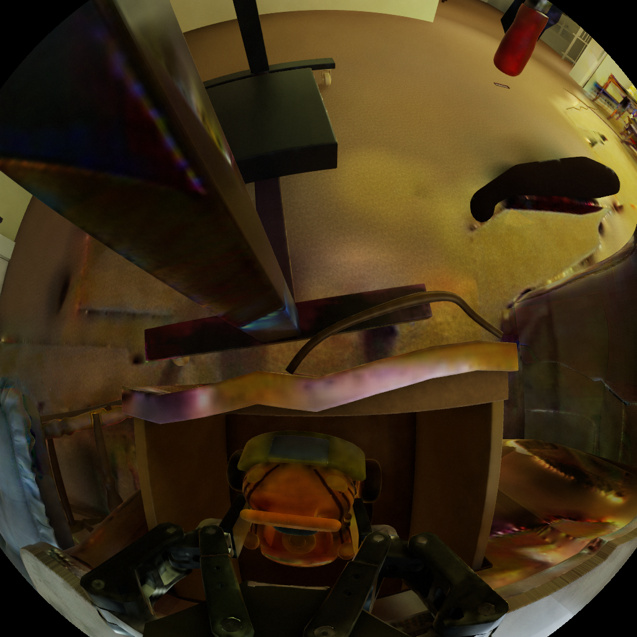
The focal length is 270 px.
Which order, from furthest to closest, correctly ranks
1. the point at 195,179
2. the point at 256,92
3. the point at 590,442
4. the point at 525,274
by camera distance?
1. the point at 525,274
2. the point at 256,92
3. the point at 590,442
4. the point at 195,179

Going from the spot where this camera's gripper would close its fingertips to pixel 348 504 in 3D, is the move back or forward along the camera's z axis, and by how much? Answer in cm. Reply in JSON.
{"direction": "back", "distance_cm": 1.8}

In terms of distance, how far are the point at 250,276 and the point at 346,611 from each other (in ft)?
0.677

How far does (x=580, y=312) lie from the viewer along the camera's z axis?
0.352m

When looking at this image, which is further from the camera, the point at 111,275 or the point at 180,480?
the point at 111,275

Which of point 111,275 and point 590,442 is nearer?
point 590,442

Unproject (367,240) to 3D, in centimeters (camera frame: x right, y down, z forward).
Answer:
(13.3, -20.9, 69.7)

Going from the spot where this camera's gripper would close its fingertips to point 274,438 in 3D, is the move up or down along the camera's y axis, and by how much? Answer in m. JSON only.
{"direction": "up", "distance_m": 0.046}

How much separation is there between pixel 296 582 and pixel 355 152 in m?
1.015

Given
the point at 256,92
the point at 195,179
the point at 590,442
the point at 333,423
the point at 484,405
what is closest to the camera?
the point at 195,179

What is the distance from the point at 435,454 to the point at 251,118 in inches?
30.41

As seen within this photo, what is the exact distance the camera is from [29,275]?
727mm

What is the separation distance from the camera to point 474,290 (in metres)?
0.662

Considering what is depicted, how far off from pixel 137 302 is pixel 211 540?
786mm

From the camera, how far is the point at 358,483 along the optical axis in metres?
0.143

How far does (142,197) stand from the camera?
0.300ft

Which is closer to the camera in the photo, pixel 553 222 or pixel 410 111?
pixel 553 222

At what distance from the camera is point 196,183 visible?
95 millimetres

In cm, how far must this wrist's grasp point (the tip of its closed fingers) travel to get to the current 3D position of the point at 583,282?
59.0

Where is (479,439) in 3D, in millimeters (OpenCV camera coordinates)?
(84, 63, 114)

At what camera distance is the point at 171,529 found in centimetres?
8.2

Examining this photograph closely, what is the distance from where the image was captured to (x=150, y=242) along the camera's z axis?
12.5 centimetres

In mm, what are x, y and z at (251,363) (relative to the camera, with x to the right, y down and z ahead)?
(-162, 109, 636)

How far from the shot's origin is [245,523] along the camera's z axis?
114 millimetres

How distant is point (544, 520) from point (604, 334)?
15.73 inches

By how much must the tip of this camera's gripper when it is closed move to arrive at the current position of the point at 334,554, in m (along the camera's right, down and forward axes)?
(0.021, 0.035, -0.011)

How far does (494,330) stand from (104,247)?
1.078m
